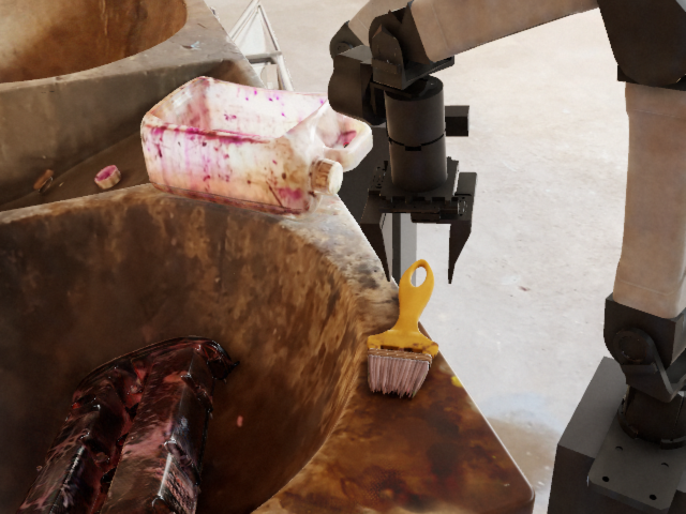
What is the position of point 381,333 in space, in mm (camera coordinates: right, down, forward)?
(40, 82, 876)

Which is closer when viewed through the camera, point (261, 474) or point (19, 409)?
point (261, 474)

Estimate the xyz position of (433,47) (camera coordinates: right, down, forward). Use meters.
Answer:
(0.079, -0.182, 0.714)

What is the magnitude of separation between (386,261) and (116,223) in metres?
0.470

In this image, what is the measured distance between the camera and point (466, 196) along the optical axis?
848 millimetres

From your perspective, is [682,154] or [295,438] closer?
[682,154]

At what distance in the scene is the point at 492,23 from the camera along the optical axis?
2.203 feet

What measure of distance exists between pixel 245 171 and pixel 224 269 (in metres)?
0.164

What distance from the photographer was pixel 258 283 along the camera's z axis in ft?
3.671

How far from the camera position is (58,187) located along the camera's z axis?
1544mm

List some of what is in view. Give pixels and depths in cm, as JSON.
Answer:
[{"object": "yellow handled paintbrush", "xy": [411, 374], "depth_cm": 81.9}, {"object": "engine valve cover", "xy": [89, 473], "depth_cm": 88.4}, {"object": "pink stained bottle cap", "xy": [110, 177], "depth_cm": 145.6}]

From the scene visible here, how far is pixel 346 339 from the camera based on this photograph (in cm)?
94.4

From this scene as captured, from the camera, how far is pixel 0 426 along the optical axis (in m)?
1.094

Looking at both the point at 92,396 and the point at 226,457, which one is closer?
the point at 92,396

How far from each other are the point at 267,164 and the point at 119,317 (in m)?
0.340

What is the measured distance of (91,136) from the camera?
5.175 ft

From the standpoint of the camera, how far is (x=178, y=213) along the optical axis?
115.1cm

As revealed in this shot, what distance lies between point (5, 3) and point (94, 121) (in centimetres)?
70.0
